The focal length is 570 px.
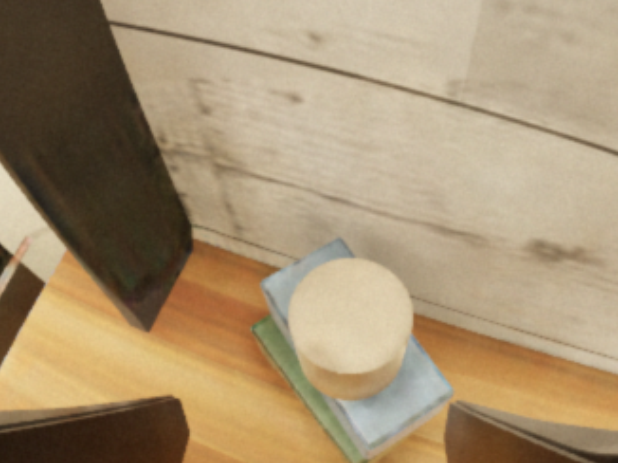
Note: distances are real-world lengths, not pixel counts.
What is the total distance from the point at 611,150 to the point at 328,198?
86 millimetres

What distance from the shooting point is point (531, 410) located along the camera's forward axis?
19.6cm

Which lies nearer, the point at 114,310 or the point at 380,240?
the point at 380,240

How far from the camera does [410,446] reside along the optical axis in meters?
0.194

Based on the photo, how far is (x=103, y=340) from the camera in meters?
0.222

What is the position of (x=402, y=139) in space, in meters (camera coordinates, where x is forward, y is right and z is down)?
(0.132, 0.022, -0.022)

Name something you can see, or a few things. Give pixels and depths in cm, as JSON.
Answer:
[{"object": "wooden cylinder", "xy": [361, 353], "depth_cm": 12.4}, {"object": "blue block", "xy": [372, 435], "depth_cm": 14.3}]

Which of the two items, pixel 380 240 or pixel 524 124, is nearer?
pixel 524 124

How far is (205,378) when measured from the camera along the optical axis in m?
0.212

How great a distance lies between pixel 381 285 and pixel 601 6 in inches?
3.09

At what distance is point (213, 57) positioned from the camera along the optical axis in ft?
0.438

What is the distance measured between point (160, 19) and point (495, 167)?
0.089 meters

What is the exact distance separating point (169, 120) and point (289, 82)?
2.06 inches

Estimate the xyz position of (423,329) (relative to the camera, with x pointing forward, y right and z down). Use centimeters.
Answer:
(21.6, 4.5, 3.9)

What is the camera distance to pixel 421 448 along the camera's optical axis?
0.194m

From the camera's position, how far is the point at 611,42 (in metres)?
0.085

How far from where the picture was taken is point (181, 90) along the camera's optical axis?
0.151m

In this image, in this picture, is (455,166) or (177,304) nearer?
(455,166)
